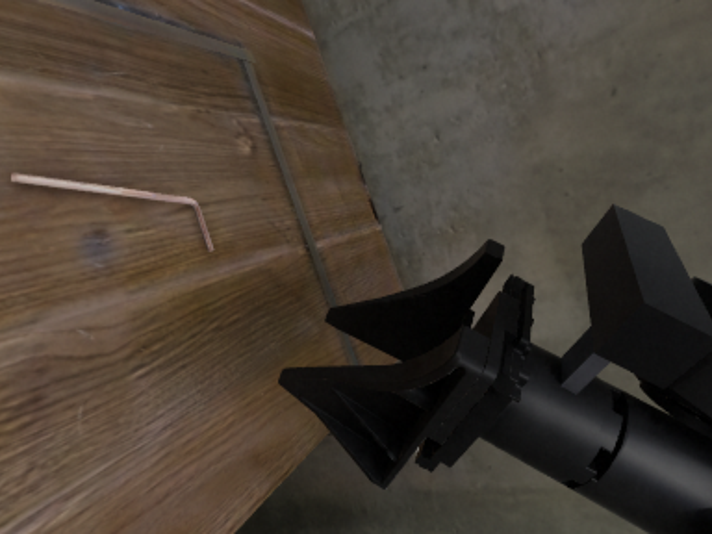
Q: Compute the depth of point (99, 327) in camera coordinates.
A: 31.1 cm
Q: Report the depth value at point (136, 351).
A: 32.9 cm
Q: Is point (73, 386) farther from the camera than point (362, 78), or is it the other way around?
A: Point (362, 78)
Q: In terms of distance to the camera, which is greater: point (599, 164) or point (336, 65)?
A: Point (336, 65)
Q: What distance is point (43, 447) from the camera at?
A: 26.4 cm
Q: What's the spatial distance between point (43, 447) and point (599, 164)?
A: 67.8 cm
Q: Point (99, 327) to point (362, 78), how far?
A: 58.5 cm
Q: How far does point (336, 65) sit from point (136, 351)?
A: 59.9 cm
